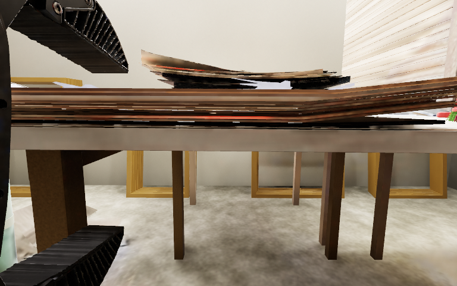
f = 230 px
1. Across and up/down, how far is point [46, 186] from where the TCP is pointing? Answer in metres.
left 0.192, down 0.054
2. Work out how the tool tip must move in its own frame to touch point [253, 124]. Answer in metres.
right 0.103, up 0.021, forward 0.019
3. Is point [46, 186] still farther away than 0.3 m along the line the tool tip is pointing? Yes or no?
no
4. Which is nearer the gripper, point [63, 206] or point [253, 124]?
point [253, 124]
